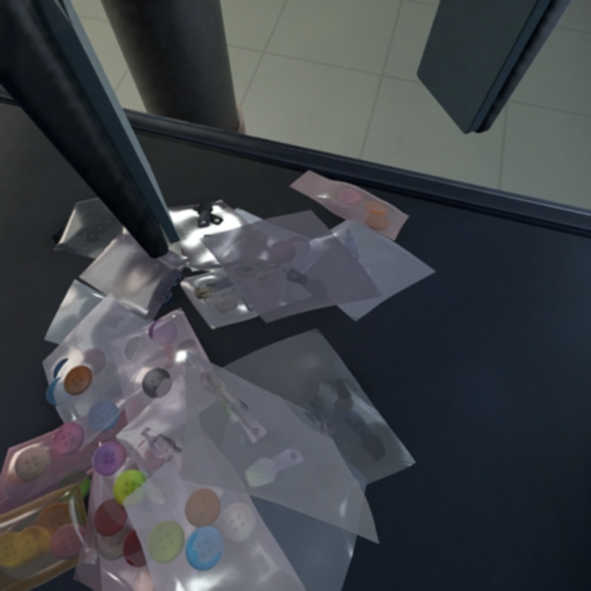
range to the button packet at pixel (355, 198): 25.3 cm
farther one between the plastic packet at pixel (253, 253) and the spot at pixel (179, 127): the spot at pixel (179, 127)
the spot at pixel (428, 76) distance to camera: 9.4 cm
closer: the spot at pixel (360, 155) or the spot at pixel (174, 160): the spot at pixel (174, 160)
